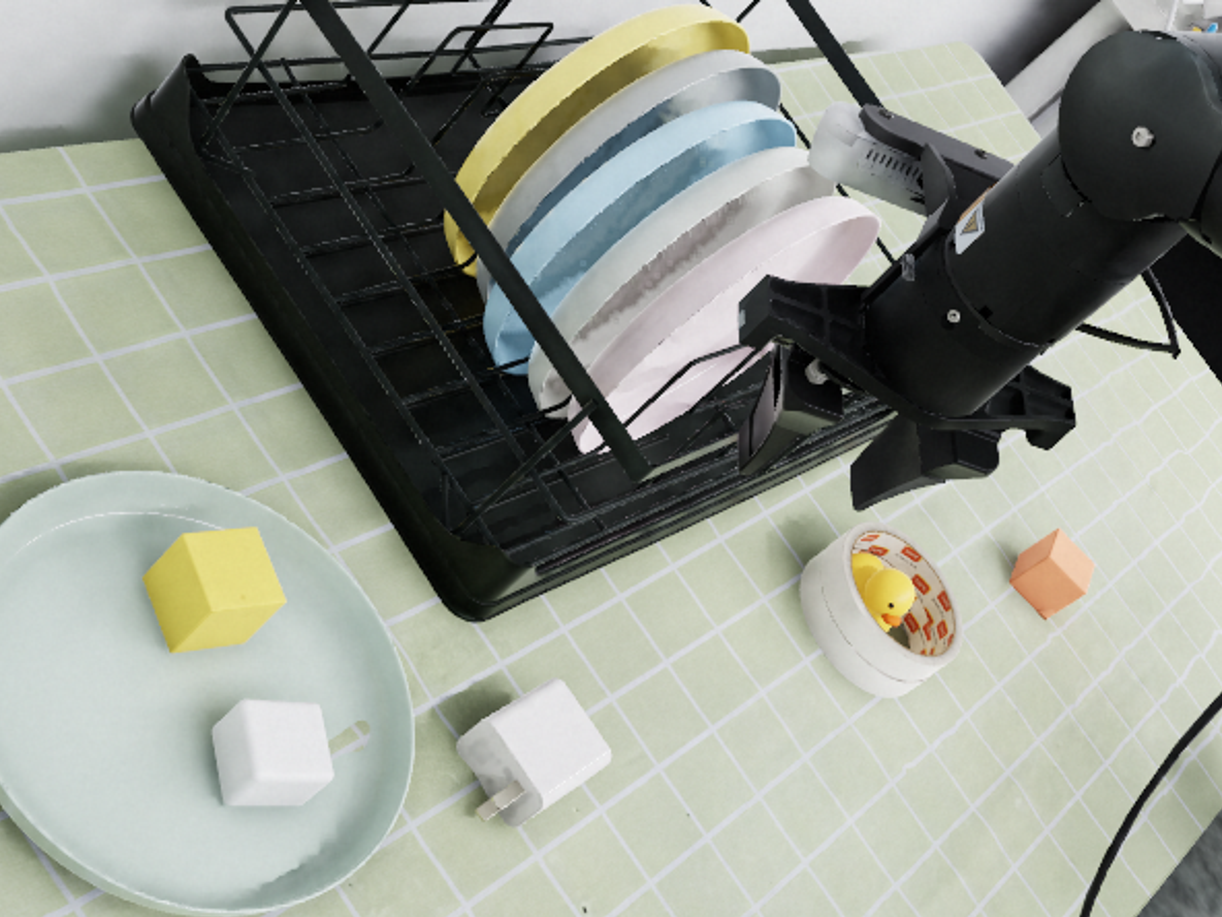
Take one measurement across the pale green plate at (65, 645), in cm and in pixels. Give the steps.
Physical size ≈ 18.5 cm
Edge pixels: (4, 520), (354, 871)
Size in the image = √((354 − 4)² + (871 − 520)²) = 496 px
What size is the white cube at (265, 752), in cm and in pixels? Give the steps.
Physical size ≈ 4.3 cm
Edge pixels: (215, 752), (330, 752)
Size in the image = 330 − 215 = 115 px
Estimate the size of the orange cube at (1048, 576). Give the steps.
Physical size ≈ 4.7 cm
Edge pixels: (1026, 598), (1079, 549)
Size in the image = √((1079 − 1026)² + (598 − 549)²) = 72 px
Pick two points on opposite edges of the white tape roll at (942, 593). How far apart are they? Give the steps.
Physical size ≈ 8.9 cm
Edge pixels: (845, 532), (936, 669)
Size in the image = √((936 − 845)² + (669 − 532)²) = 164 px
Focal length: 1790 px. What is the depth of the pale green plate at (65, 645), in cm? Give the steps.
Depth = focal length × physical size / size in the image = 1790 × 18.5 / 496 = 66.8 cm
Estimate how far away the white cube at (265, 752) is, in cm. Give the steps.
Depth = focal length × physical size / size in the image = 1790 × 4.3 / 115 = 66.9 cm
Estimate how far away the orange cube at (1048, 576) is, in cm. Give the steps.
Depth = focal length × physical size / size in the image = 1790 × 4.7 / 72 = 116.8 cm
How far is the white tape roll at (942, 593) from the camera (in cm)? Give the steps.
Depth = focal length × physical size / size in the image = 1790 × 8.9 / 164 = 97.1 cm
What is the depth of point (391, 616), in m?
0.78
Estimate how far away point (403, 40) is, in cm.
102.2
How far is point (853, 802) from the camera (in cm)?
91.7
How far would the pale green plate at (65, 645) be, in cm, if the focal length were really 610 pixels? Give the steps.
Depth = focal length × physical size / size in the image = 610 × 18.5 / 496 = 22.8 cm
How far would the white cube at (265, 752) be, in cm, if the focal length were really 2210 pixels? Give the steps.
Depth = focal length × physical size / size in the image = 2210 × 4.3 / 115 = 82.6 cm
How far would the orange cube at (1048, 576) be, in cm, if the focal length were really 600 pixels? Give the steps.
Depth = focal length × physical size / size in the image = 600 × 4.7 / 72 = 39.2 cm
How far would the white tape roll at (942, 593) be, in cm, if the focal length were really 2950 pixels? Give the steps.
Depth = focal length × physical size / size in the image = 2950 × 8.9 / 164 = 160.1 cm
